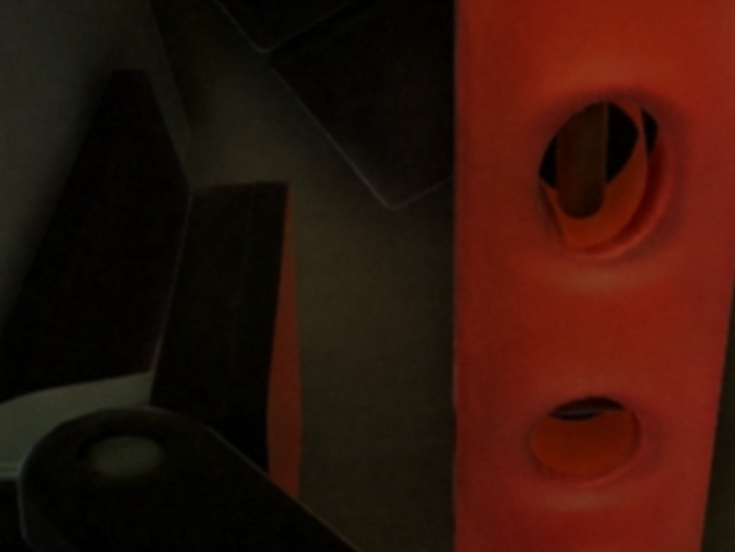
Determine the distance from pixel (x=200, y=499) to pixel (x=632, y=549).
A) 549 mm
B) 1201 mm
C) 251 mm
D) 2627 mm
=> C
Pixel (x=240, y=134): more than 600 mm from the lens or not?
A) No
B) Yes
=> A
Tell me which of pixel (x=200, y=499) and pixel (x=120, y=174) is more distant from the lens.
A) pixel (x=120, y=174)
B) pixel (x=200, y=499)
=> A
If I'm looking through this camera, how far away is pixel (x=22, y=517)?
A) 41 mm
B) 69 mm
C) 115 mm
D) 193 mm
=> C
